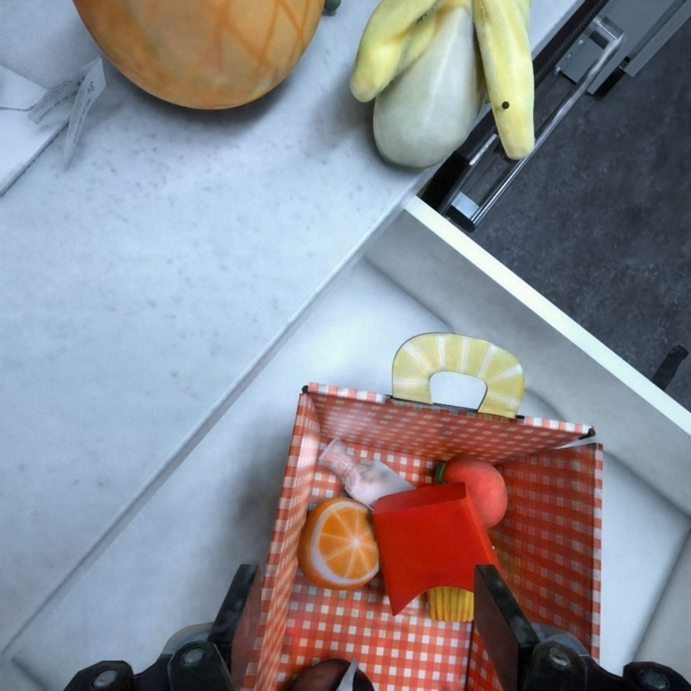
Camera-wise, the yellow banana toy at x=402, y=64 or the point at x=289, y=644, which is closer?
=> yellow banana toy at x=402, y=64
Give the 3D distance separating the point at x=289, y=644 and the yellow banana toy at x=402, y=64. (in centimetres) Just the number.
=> 33.6
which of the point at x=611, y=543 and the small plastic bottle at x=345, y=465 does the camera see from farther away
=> point at x=611, y=543
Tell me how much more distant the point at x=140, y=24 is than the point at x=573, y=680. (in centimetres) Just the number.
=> 4.1
